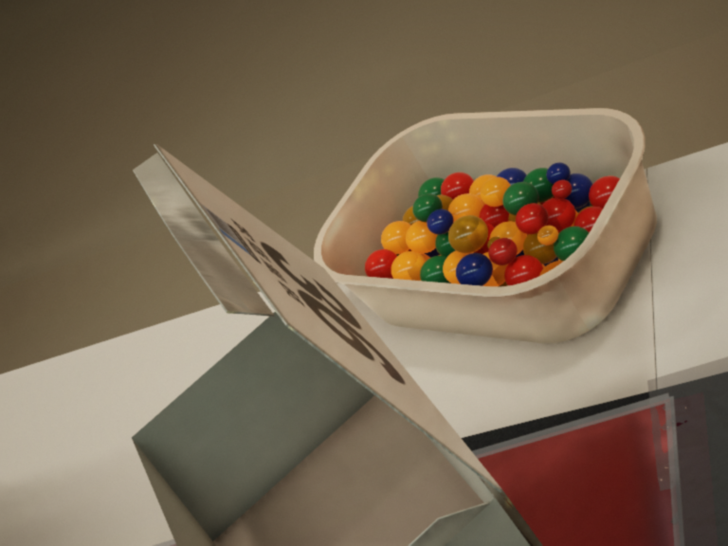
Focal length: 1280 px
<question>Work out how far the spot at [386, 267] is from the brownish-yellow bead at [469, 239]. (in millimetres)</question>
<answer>about 63 millimetres</answer>
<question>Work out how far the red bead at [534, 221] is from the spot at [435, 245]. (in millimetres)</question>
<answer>about 68 millimetres</answer>
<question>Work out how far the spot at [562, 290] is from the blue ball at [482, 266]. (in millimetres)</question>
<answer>about 43 millimetres</answer>
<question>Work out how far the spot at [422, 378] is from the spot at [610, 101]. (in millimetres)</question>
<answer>about 1479 millimetres</answer>
